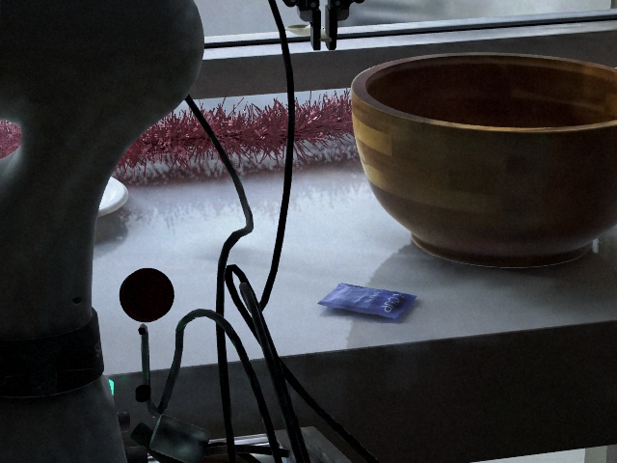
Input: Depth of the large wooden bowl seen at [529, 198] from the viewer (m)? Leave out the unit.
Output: 2.60
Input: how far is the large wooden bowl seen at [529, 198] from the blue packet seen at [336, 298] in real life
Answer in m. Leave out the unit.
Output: 0.20
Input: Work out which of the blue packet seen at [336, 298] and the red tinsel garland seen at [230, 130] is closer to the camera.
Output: blue packet
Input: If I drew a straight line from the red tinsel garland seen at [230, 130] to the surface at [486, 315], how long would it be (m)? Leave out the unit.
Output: 0.53
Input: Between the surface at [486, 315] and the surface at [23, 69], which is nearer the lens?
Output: surface at [23, 69]
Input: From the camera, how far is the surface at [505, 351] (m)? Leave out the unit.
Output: 2.51
